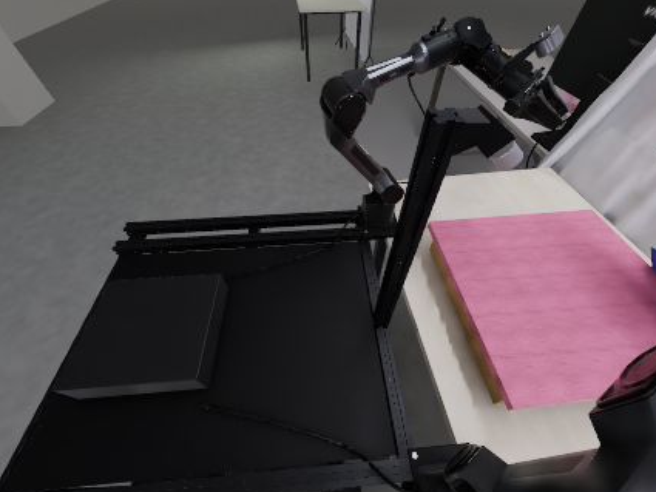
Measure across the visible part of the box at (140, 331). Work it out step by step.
True size ~ 24.7 cm
Opposite edges: (137, 279), (144, 393)
Size in the image = sqrt((144 - 137)**2 + (393 - 279)**2) = 114 px
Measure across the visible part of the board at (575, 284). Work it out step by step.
True size ~ 47.2 cm
Opposite edges: (463, 331), (640, 257)
Size in the image = sqrt((640 - 463)**2 + (331 - 257)**2) = 192 px
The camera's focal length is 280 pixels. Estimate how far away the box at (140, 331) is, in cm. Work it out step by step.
Distance = focal length * true size / size in the image = 280 * 24.7 / 114 = 60.7 cm
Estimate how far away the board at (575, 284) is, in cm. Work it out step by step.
Distance = focal length * true size / size in the image = 280 * 47.2 / 192 = 68.8 cm
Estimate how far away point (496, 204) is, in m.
0.942
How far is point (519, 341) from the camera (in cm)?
54.0
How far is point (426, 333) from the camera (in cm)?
65.0
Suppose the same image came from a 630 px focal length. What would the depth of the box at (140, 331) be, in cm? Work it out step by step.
Distance = focal length * true size / size in the image = 630 * 24.7 / 114 = 136.5 cm
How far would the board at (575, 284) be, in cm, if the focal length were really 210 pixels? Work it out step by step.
Distance = focal length * true size / size in the image = 210 * 47.2 / 192 = 51.6 cm
